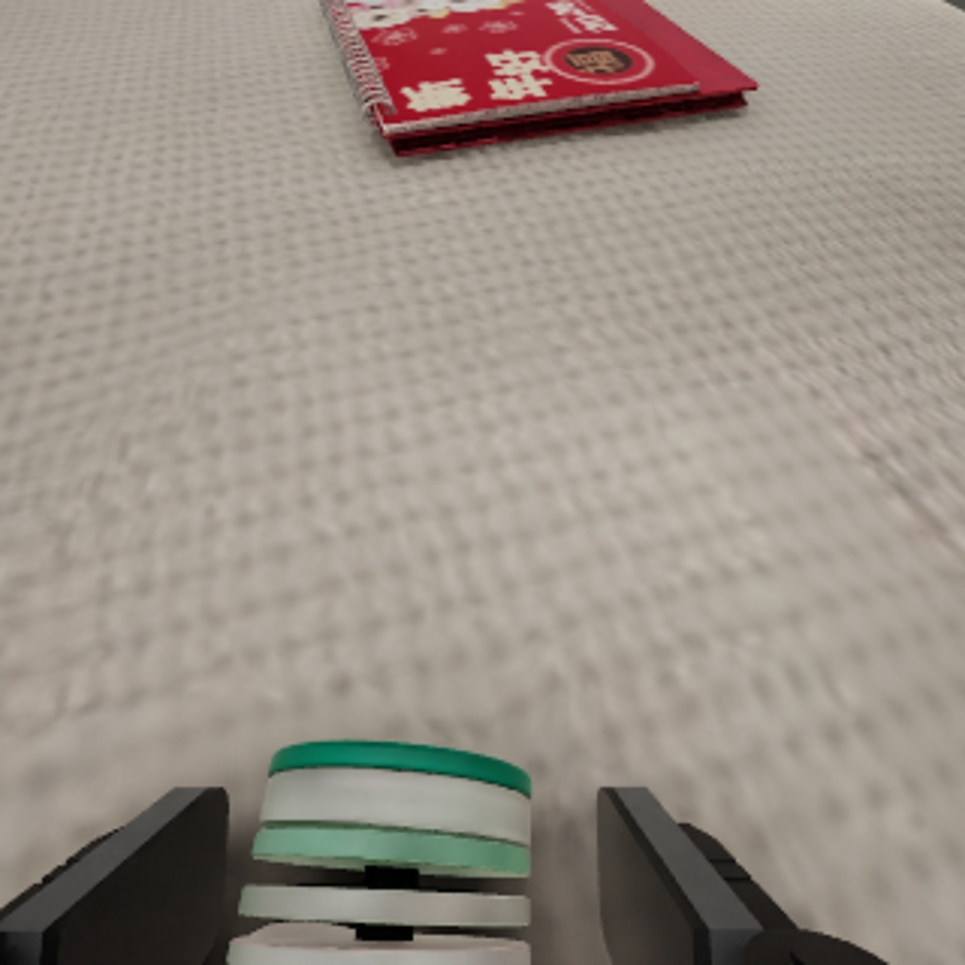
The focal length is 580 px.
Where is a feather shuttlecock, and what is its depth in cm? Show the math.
Location: (408, 794)
Edges: (253, 851), (527, 851)
Span in pixels = 527 - 253 = 274 px
Actual span ~ 3.4 cm
Depth = focal length * actual span / span in pixels = 580 * 3.4 / 274 = 7.2 cm
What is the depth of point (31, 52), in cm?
30.8
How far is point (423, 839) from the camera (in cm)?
6.6
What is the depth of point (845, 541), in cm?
13.5
